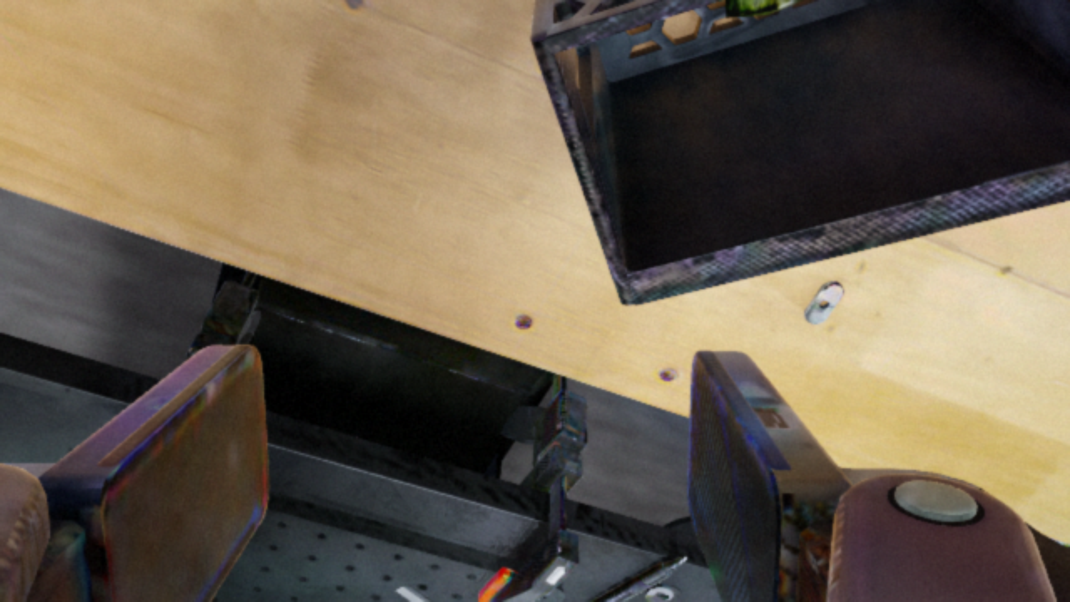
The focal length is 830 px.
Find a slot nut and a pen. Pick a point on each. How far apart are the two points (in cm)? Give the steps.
Slot nut: pixel (821, 315), depth ~ 39.3 cm
Pen: pixel (636, 586), depth ~ 55.5 cm
Gap in the image plane ~ 19.5 cm
Depth gap = 55.5 - 39.3 = 16.2 cm
Total distance = sqrt(gap in the image plane**2 + depth gap**2) = sqrt(19.5**2 + 16.2**2) = 25.4 cm
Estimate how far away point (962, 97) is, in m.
0.235
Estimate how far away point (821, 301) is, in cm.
38.8
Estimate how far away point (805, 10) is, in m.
0.304
